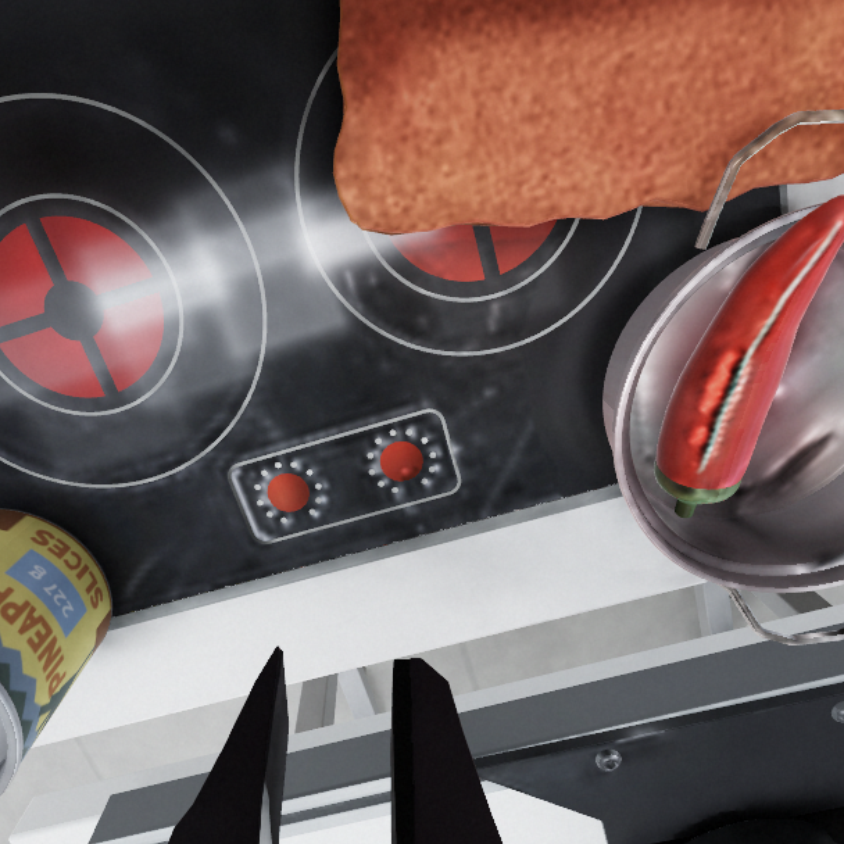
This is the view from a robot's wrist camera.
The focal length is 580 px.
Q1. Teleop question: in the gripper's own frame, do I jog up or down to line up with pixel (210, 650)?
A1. down

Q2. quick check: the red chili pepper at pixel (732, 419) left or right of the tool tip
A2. right

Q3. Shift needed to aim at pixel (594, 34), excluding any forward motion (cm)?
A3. right: 5.6, then up: 11.5

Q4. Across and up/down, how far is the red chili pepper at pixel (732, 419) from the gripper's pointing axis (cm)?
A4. right: 9.2, then up: 3.6

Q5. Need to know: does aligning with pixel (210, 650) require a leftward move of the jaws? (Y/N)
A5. Y.

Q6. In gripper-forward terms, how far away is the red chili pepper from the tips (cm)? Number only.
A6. 4.9

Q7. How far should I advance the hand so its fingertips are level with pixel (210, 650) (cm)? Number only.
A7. 6.4

